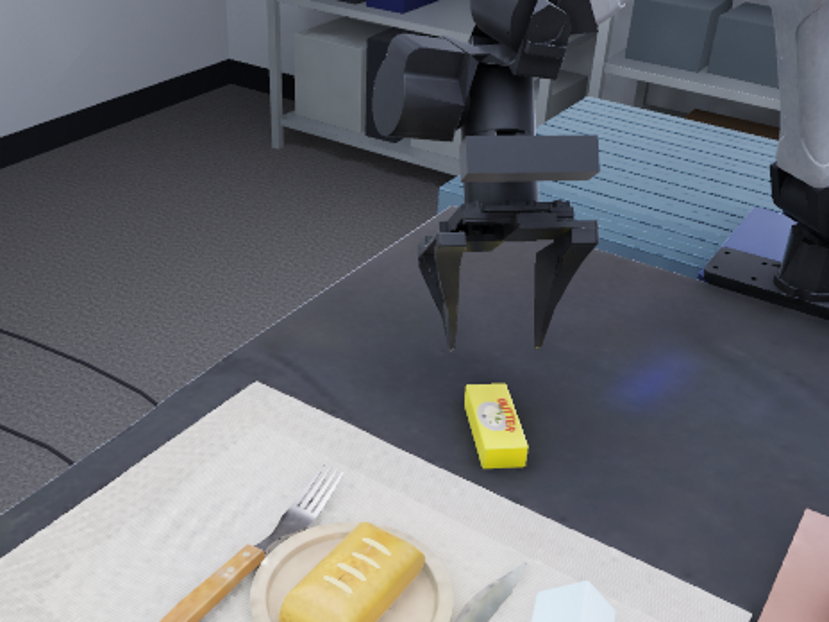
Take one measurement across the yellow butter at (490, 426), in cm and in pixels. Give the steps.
True size ≈ 3.9 cm
Edge pixels: (471, 432), (517, 419)
Apparent size = √((517 - 471)² + (432 - 419)²) = 48 px
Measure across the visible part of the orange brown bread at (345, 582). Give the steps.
True size ≈ 5.0 cm
Edge pixels: (321, 561), (382, 614)
Apparent size = √((382 - 321)² + (614 - 561)²) = 81 px
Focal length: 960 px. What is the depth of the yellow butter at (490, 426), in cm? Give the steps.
Distance from the camera = focal length · true size / apparent size = 960 · 3.9 / 48 = 78.0 cm
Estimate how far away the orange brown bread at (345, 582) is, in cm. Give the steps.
Distance from the camera = focal length · true size / apparent size = 960 · 5.0 / 81 = 59.3 cm
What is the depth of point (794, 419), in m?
0.818
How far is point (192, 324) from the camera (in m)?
2.436
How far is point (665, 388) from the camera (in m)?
0.848
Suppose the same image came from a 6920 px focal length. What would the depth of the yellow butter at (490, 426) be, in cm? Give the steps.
Distance from the camera = focal length · true size / apparent size = 6920 · 3.9 / 48 = 562.2 cm
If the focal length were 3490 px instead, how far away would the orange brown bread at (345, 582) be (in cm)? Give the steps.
Distance from the camera = focal length · true size / apparent size = 3490 · 5.0 / 81 = 215.4 cm
